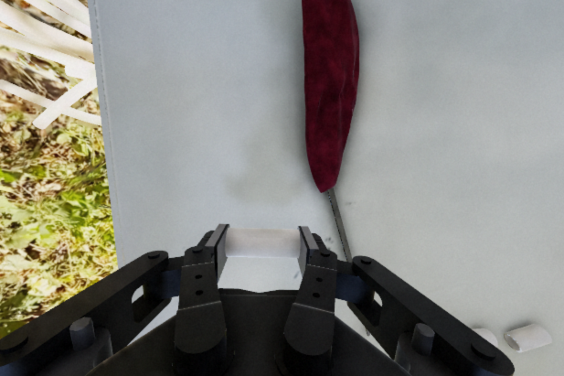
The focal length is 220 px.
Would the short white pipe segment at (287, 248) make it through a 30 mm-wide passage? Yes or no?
Yes

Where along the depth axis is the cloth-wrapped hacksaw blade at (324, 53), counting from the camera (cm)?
Approx. 15.6 cm

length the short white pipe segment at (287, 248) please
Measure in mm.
Approx. 47 mm

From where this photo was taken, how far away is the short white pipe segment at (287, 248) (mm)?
Approx. 138 mm

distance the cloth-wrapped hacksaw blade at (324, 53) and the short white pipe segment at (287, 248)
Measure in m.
Approx. 0.139 m

